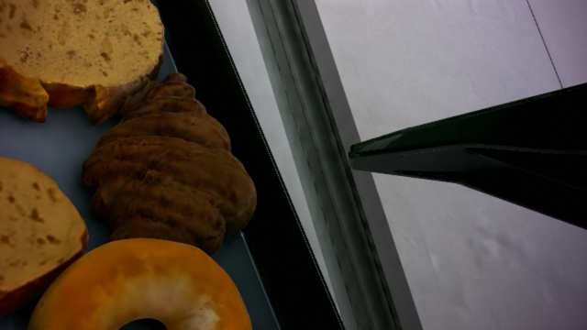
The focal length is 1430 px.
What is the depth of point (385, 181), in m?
0.732
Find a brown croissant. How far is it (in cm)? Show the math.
Position in the image: (160, 168)
Edge pixels: (118, 124), (218, 250)
Span in the image = sqrt((218 - 118)**2 + (250 - 124)**2) = 161 px
Actual span ~ 7.5 cm
Distance = focal length * actual span / span in the image = 1430 * 7.5 / 161 = 66.6 cm
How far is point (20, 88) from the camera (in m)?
0.653
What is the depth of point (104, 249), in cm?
60.4
